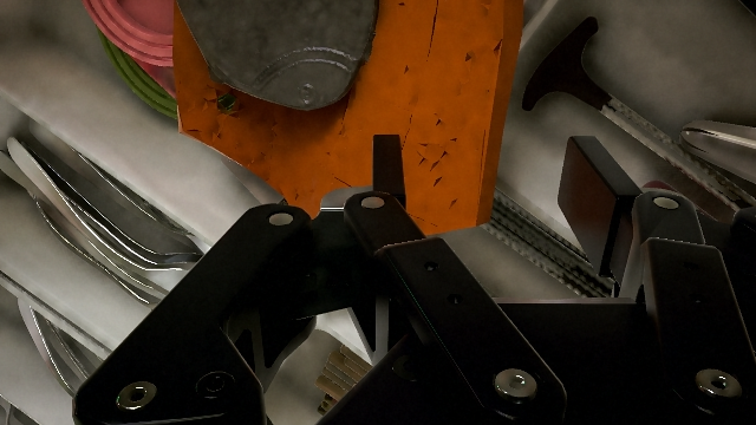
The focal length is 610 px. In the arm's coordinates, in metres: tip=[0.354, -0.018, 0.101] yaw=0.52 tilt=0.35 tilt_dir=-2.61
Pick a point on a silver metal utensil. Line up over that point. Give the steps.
Silver metal utensil: pixel (736, 146)
Going straight down, the gripper lands at: (496, 127)
Gap right in the image ≈ 0.080 m
Gap up in the image ≈ -0.015 m
Image right, in the arm's axes = (cos(yaw), sin(yaw)) = (cos(0.52), sin(0.52)) = (0.868, 0.497)
Image up, in the arm's axes = (-sin(yaw), cos(yaw)) = (-0.497, 0.868)
Move = gap right × image right + gap up × image up = 0.080 × (0.868, 0.497) + (-0.015) × (-0.497, 0.868) = (0.077, 0.027) m
Goal = tip + move = (0.354, -0.018) + (0.077, 0.027) = (0.431, 0.009) m
Length of the move = √(0.077² + 0.027²) = 0.082 m
Lined up already (within 0.02 m)? 0.082 ≥ 0.02, so no
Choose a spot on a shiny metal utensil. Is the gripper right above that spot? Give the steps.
Shiny metal utensil: pixel (53, 229)
Going straight down, the gripper lands at: (496, 127)
Gap right in the image ≈ -0.271 m
Gap up in the image ≈ -0.128 m
Image right, in the arm's axes = (cos(yaw), sin(yaw)) = (cos(0.52), sin(0.52)) = (0.868, 0.497)
Image up, in the arm's axes = (-sin(yaw), cos(yaw)) = (-0.497, 0.868)
Move = gap right × image right + gap up × image up = -0.271 × (0.868, 0.497) + (-0.128) × (-0.497, 0.868) = (-0.172, -0.246) m
Goal = tip + move = (0.354, -0.018) + (-0.172, -0.246) = (0.182, -0.264) m
Length of the move = √((-0.172)² + (-0.246)²) = 0.300 m
Lined up (within 0.02 m)? 0.300 ≥ 0.02, so no
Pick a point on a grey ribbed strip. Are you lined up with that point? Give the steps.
Grey ribbed strip: pixel (496, 226)
Going straight down, the gripper lands at: (496, 127)
Gap right in the image ≈ -0.003 m
Gap up in the image ≈ -0.072 m
Image right, in the arm's axes = (cos(yaw), sin(yaw)) = (cos(0.52), sin(0.52)) = (0.868, 0.497)
Image up, in the arm's axes = (-sin(yaw), cos(yaw)) = (-0.497, 0.868)
Move = gap right × image right + gap up × image up = -0.003 × (0.868, 0.497) + (-0.072) × (-0.497, 0.868) = (0.033, -0.064) m
Goal = tip + move = (0.354, -0.018) + (0.033, -0.064) = (0.387, -0.082) m
Length of the move = √(0.033² + (-0.064)²) = 0.072 m
Lined up (within 0.02 m)? 0.072 ≥ 0.02, so no
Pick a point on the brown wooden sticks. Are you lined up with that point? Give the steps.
Brown wooden sticks: pixel (338, 357)
Going straight down, the gripper lands at: (496, 127)
Gap right in the image ≈ -0.086 m
Gap up in the image ≈ -0.184 m
Image right, in the arm's axes = (cos(yaw), sin(yaw)) = (cos(0.52), sin(0.52)) = (0.868, 0.497)
Image up, in the arm's axes = (-sin(yaw), cos(yaw)) = (-0.497, 0.868)
Move = gap right × image right + gap up × image up = -0.086 × (0.868, 0.497) + (-0.184) × (-0.497, 0.868) = (0.017, -0.202) m
Goal = tip + move = (0.354, -0.018) + (0.017, -0.202) = (0.371, -0.220) m
Length of the move = √(0.017² + (-0.202)²) = 0.203 m
Lined up (within 0.02 m)? 0.203 ≥ 0.02, so no
